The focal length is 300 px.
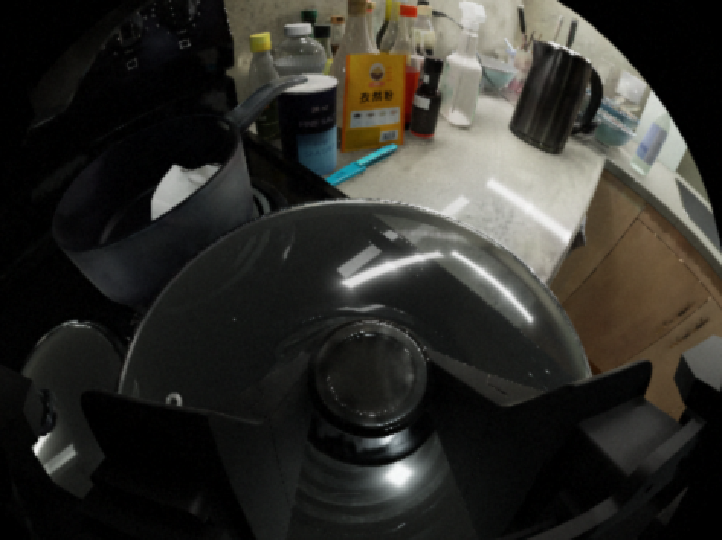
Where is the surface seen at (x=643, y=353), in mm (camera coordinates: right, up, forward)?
(1123, -334, 758)

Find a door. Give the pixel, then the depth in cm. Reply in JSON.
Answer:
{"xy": [631, 296], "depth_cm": 74.1}

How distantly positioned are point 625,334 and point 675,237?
0.460 metres

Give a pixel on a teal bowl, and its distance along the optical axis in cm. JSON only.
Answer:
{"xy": [606, 136], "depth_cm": 62.1}

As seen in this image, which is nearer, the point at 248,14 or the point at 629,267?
the point at 248,14

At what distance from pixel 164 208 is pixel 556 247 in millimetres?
480

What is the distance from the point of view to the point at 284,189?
323 mm

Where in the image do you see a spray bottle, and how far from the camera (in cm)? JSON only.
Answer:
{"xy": [458, 81], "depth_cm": 48.9}

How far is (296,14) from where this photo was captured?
422 mm

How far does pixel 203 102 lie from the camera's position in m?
0.338

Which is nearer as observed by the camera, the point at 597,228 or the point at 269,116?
the point at 269,116

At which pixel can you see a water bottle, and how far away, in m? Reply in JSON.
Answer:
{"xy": [647, 148], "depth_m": 0.520}

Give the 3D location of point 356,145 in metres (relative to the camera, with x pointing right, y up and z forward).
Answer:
(-0.007, 0.206, 0.460)

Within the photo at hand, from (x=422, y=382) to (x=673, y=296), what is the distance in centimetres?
115.2

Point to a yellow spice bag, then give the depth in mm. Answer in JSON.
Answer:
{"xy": [365, 78], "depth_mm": 378}

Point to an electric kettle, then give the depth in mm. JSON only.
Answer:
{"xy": [562, 77], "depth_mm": 407}

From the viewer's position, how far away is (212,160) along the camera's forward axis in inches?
11.71

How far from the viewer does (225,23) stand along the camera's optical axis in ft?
0.873

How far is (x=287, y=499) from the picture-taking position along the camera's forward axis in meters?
0.060

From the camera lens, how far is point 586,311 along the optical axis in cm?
93.3

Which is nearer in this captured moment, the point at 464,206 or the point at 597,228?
the point at 464,206

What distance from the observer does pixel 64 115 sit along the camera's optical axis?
0.184 metres

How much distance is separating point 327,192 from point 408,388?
0.258 m
